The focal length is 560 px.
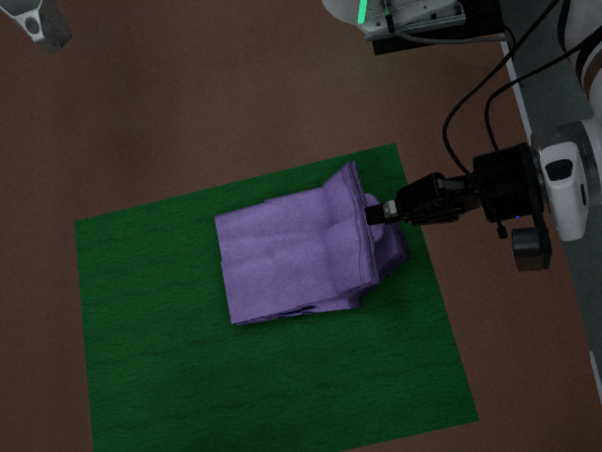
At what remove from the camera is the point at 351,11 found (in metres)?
0.883

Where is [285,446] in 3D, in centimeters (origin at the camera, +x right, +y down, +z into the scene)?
(-1.8, 25.6, 64.7)

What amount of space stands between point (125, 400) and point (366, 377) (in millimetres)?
295

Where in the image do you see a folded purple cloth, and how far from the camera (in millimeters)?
(260, 242), 708 millimeters

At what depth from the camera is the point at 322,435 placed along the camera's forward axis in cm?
64.6

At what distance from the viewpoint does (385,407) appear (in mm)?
648

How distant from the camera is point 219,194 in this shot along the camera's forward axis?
755 mm

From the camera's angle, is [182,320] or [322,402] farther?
[182,320]

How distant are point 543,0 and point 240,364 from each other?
1625 millimetres

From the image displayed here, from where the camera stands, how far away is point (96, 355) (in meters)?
0.704

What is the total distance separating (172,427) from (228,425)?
0.226 ft

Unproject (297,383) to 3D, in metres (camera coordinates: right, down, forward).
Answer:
(-0.004, 0.188, 0.667)

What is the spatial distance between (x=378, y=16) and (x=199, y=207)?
0.430 meters

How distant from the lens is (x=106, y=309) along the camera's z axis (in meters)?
0.722

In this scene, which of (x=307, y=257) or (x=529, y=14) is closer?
(x=307, y=257)

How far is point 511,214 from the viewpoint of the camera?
1.912ft

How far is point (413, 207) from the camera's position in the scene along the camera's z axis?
1.922 ft

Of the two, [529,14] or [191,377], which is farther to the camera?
[529,14]
